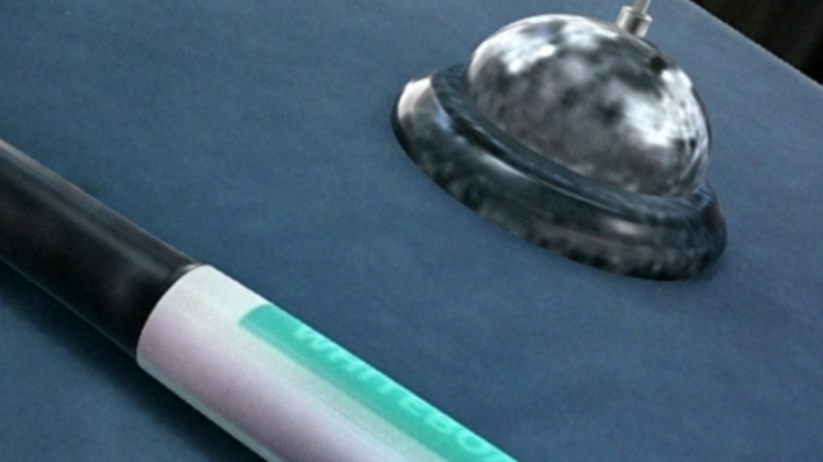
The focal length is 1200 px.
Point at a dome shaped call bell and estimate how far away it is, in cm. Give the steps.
Pixel: (598, 137)
Edges: (517, 21), (634, 277)
Size in the image = √((634 - 517)² + (277 - 21)²) = 281 px
Actual size ≈ 6.4 cm
Depth = focal length × actual size / size in the image = 1200 × 6.4 / 281 = 27.3 cm
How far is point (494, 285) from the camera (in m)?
0.228
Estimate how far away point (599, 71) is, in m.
0.256
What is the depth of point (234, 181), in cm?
22.5
